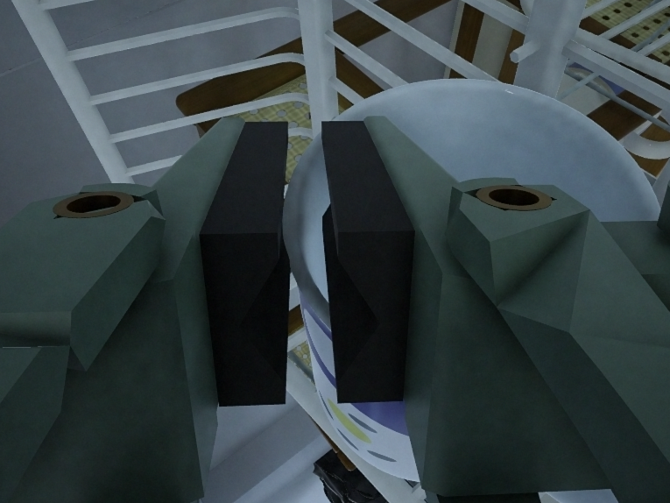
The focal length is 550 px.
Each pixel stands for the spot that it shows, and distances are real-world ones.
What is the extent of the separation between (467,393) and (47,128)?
1.482 feet

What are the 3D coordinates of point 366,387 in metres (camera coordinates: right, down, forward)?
(0.004, 0.015, 0.061)

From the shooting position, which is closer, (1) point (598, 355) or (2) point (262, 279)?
(1) point (598, 355)

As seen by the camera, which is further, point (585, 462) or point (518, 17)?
point (518, 17)

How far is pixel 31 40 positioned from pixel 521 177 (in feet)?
1.217

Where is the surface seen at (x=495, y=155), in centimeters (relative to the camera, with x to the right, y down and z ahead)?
(3.5, -2.1, 12.0)

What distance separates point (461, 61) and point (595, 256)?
138 mm

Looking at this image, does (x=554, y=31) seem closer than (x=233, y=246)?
No

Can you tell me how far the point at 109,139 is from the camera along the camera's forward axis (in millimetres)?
249

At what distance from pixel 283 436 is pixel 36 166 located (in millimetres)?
995

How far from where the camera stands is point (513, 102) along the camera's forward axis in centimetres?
10.6

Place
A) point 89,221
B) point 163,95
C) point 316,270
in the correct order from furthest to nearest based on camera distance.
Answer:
point 163,95
point 316,270
point 89,221

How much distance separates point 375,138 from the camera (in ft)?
0.279

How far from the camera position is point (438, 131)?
11.7cm

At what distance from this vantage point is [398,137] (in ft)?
0.273

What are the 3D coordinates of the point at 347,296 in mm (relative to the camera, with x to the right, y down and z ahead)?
(2, 6, 71)

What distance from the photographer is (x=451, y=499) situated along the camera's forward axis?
53mm

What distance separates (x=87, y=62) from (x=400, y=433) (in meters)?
0.396

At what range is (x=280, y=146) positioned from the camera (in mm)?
82

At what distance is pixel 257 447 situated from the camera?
1274 mm

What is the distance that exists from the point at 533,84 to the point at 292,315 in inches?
22.89

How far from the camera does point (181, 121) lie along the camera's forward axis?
252 millimetres

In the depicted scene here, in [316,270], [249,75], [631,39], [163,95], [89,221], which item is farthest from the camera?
[163,95]
